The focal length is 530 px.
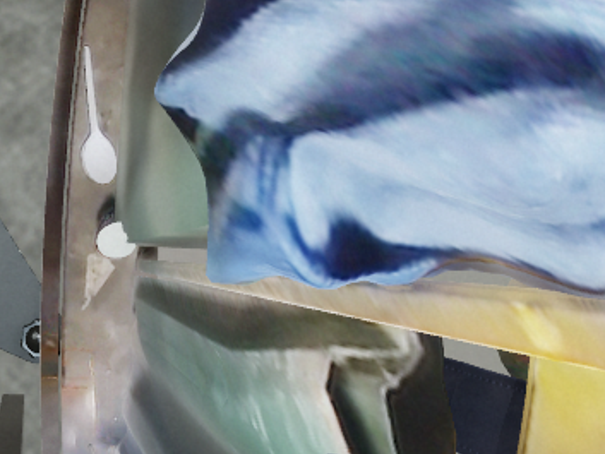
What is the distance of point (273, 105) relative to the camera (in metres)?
0.124

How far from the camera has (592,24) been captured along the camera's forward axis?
0.074 m

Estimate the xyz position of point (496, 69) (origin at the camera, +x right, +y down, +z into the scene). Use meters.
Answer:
(0.032, -0.025, 0.080)

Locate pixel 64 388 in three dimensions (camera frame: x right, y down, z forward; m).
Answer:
(-0.246, 0.167, 0.493)

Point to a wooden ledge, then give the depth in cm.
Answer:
(83, 382), 50.3 cm

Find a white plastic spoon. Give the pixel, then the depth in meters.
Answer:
(100,172), 0.521 meters

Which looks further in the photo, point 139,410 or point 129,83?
point 129,83

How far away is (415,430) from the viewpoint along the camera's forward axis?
0.485 ft

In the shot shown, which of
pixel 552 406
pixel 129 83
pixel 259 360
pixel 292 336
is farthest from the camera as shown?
pixel 129 83

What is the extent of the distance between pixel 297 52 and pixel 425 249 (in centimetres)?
5.2

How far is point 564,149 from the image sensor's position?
7.4cm

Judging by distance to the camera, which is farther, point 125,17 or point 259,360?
point 125,17

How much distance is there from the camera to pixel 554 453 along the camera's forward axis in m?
0.094

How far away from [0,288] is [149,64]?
55.6 cm

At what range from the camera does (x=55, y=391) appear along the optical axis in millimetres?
540

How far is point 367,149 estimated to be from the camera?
0.108m

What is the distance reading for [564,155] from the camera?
74 mm

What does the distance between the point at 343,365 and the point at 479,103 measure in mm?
113

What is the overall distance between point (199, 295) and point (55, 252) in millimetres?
329
